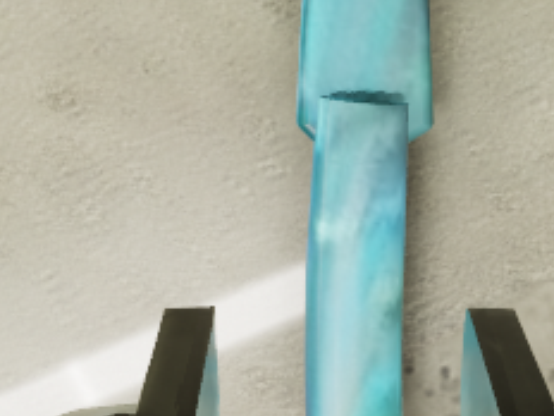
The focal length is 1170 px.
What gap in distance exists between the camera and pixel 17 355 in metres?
0.243

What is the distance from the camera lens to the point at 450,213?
0.231m

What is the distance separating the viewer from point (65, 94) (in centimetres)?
22.7

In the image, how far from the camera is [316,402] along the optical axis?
9.12 inches

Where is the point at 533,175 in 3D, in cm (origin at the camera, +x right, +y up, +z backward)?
(5.0, 0.6, -22.9)

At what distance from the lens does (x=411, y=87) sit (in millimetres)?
215

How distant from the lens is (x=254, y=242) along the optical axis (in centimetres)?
23.5

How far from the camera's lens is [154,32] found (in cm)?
22.3

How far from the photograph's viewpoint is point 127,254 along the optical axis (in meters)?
0.236

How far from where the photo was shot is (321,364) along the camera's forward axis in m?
0.229
